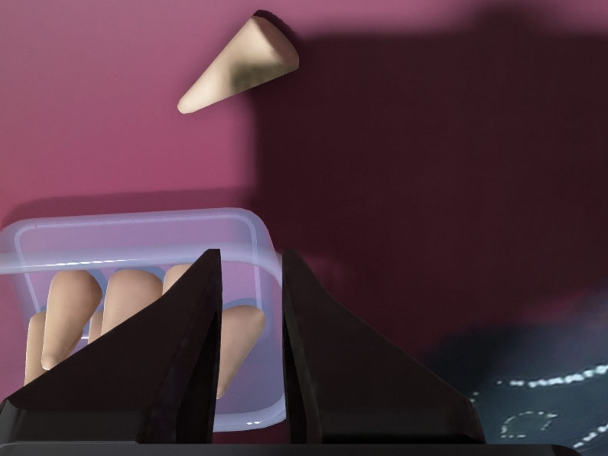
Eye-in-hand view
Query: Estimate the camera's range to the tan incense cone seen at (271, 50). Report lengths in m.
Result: 0.186 m
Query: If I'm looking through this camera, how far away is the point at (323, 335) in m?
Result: 0.107 m
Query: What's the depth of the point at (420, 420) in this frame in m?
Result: 0.084 m
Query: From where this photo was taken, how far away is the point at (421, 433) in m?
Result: 0.082 m
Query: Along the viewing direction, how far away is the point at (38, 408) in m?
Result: 0.083 m
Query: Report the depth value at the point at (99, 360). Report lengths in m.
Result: 0.096 m
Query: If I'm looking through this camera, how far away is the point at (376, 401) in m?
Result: 0.087 m
